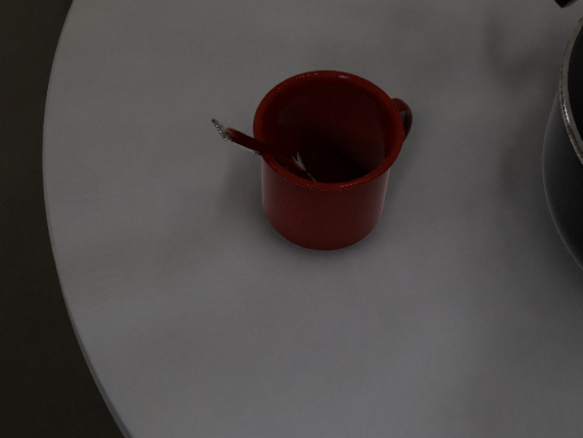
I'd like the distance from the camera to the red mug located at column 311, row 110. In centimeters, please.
80
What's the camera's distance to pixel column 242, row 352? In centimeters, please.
76
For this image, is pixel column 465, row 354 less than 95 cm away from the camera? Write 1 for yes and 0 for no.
1
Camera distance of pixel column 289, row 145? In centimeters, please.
82
